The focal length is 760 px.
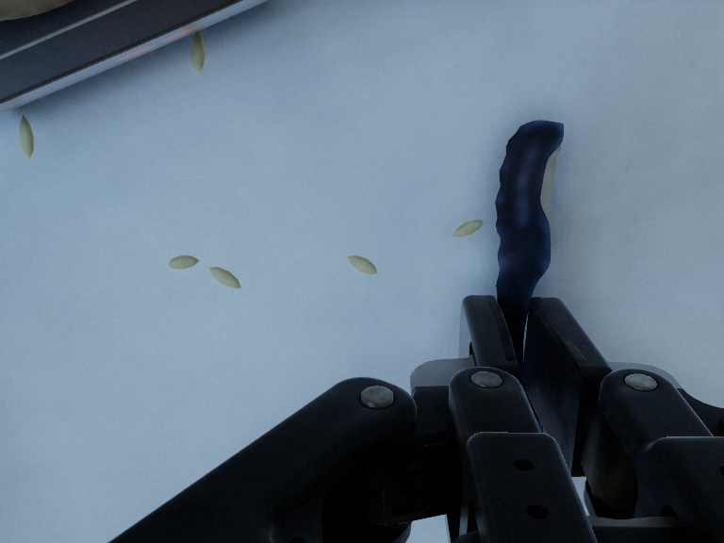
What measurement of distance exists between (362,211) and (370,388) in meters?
0.075

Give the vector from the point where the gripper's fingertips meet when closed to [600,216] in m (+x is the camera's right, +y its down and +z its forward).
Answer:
(0.025, -0.027, 0.016)

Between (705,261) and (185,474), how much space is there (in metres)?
0.145

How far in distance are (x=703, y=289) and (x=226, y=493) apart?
140mm

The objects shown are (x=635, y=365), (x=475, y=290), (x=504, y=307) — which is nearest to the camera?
(x=635, y=365)

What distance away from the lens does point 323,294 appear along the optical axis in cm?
19.2

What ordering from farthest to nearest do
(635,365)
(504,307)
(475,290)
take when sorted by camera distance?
(475,290) → (504,307) → (635,365)

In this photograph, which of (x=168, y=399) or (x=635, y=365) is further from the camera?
(x=168, y=399)

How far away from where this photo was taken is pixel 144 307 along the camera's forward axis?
19.4 centimetres

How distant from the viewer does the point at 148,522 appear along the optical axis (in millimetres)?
91

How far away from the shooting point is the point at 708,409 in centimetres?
12.7

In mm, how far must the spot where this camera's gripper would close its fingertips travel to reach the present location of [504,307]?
6

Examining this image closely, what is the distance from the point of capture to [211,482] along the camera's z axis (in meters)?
0.098

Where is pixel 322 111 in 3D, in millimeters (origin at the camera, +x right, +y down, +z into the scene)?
(-9, -38, 181)

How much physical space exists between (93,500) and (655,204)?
0.545ft

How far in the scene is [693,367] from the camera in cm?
19.5

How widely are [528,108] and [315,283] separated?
0.067 meters

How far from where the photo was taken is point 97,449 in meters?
0.204

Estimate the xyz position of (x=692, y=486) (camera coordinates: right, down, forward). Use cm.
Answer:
(4.0, 2.6, 9.2)

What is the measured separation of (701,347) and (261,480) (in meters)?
0.137

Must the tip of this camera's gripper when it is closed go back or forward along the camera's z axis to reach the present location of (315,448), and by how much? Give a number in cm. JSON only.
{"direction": "back", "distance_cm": 6.4}

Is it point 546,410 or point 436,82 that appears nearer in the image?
point 546,410

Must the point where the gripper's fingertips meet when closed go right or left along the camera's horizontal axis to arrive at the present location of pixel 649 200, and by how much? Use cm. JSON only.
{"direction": "right", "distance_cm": 3.7}

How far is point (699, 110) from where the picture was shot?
0.179 metres

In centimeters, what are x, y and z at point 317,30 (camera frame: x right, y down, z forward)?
(-1.0, -5.6, 17.7)

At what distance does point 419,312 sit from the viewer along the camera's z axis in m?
0.193
